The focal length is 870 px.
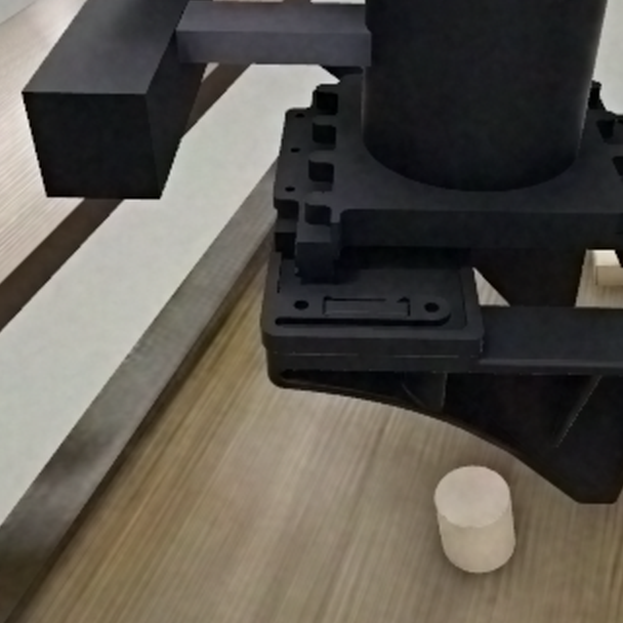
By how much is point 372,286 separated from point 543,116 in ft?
0.184

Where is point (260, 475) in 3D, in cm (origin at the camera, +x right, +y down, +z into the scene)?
(-2.3, 7.5, 40.3)

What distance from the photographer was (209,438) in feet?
1.405

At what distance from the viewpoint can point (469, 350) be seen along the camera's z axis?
192 millimetres

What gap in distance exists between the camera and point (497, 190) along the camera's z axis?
205 mm

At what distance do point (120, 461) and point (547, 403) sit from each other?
260 mm

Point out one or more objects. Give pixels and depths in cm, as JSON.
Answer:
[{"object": "light wooden cylinder", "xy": [475, 541], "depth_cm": 32.6}]

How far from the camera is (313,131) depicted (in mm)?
235

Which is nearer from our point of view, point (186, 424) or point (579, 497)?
point (579, 497)

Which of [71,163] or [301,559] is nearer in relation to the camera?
[71,163]

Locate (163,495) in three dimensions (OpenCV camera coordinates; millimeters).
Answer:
(-68, 85, 406)

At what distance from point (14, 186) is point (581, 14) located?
0.272m

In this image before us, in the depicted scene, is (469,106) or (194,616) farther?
(194,616)

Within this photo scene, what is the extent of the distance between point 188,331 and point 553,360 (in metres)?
0.328

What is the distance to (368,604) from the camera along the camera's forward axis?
33.9 cm

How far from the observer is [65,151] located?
0.609ft

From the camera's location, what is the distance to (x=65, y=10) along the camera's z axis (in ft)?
1.865

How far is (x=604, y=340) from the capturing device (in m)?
0.198
